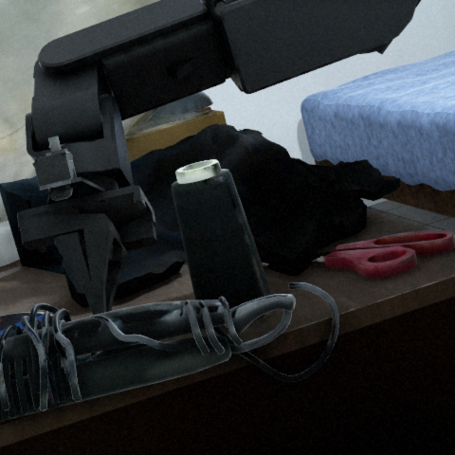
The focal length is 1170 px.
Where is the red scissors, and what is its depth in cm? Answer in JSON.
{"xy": [376, 260], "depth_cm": 90.5}
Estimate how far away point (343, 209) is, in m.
1.037
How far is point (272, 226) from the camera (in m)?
1.018
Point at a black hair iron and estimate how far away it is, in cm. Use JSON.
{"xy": [9, 380], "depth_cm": 76.8}
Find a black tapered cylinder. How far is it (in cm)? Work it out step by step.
Pixel: (220, 248)
Edge pixels: (184, 245), (248, 223)
Apparent span = sqrt((248 - 184)^2 + (245 - 223)^2) = 68 px
True span: about 5.0 cm
Depth = focal length * true span / apparent span = 1170 * 5.0 / 68 = 86.0 cm
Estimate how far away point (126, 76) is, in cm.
100.1
